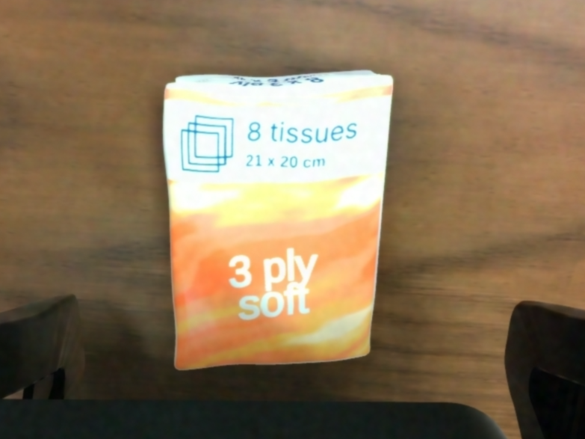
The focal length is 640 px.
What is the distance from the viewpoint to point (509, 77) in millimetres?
165

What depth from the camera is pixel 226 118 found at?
0.136 meters

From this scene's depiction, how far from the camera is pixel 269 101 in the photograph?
136 millimetres

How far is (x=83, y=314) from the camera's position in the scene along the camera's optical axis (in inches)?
7.47

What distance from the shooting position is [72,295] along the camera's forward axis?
121 millimetres

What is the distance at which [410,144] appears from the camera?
0.171 m

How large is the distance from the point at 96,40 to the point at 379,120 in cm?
7.1

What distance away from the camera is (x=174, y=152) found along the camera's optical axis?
13.9 cm

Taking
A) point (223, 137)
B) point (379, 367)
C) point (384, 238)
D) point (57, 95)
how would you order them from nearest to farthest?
point (223, 137)
point (57, 95)
point (384, 238)
point (379, 367)

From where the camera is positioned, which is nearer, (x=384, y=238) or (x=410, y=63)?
(x=410, y=63)

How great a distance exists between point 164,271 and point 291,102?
72mm

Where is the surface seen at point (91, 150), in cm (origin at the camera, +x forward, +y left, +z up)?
(16.7, 5.3, 1.8)

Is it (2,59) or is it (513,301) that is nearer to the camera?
(2,59)

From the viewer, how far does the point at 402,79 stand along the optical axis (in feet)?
0.535

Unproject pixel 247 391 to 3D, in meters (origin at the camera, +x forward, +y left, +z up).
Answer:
(0.206, 0.014, -0.055)

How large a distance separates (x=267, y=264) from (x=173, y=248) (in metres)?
0.022

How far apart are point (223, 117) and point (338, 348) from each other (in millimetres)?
68

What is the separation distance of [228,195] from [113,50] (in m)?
0.048

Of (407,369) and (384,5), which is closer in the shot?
(384,5)

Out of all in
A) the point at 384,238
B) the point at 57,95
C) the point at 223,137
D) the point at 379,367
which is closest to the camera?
the point at 223,137

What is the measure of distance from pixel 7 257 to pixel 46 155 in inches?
1.37

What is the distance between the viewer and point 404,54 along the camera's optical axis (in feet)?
0.526

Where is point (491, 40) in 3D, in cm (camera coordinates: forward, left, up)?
(16.0, -4.8, 4.4)
